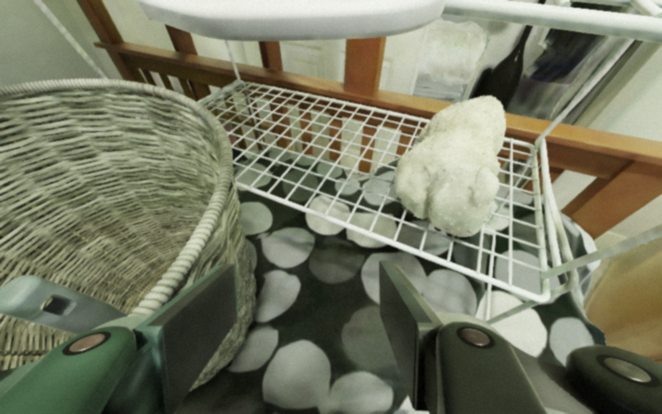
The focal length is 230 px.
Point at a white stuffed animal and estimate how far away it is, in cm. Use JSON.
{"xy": [453, 136], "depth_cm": 22.3}
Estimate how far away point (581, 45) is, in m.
1.12
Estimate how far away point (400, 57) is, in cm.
114.0
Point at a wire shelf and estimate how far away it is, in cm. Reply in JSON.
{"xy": [564, 16], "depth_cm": 8.3}
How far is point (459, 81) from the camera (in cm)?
128.0
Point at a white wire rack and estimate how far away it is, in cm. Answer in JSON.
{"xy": [540, 228], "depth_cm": 24.6}
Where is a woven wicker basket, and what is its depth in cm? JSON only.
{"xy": [195, 193], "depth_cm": 28.5}
